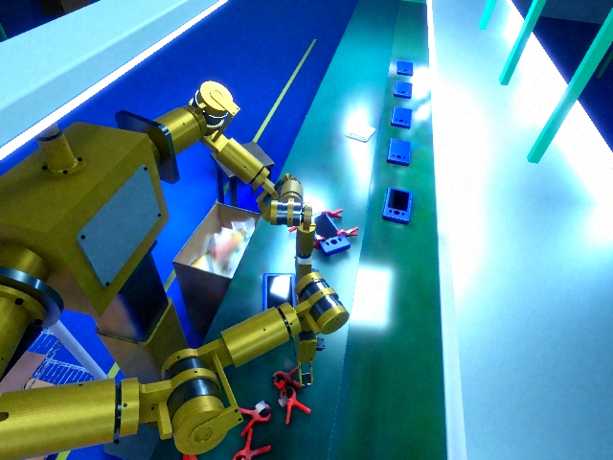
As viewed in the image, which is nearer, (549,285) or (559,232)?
(549,285)

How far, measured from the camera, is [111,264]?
75.2 cm

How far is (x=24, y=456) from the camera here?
443 millimetres

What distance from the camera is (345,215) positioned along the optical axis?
1.522 metres

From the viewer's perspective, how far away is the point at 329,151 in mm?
1841

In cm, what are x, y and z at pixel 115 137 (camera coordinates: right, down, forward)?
(-40.0, -19.3, 77.7)

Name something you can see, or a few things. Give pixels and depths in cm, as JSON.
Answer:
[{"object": "red clamp", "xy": [268, 409], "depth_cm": 95.8}]

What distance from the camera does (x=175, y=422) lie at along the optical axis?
50.1cm

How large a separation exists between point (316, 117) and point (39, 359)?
1.645 metres

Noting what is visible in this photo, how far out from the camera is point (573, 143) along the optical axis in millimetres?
1034

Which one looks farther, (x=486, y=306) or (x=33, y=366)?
(x=33, y=366)

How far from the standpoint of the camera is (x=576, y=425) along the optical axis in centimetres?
50.1

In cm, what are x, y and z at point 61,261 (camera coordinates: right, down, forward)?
(-41.6, 5.3, 63.2)

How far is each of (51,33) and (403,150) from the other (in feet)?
5.490

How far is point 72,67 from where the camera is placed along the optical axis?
0.313 meters

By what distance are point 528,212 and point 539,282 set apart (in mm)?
201

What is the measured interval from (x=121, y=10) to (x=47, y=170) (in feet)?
1.296

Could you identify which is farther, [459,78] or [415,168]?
[415,168]
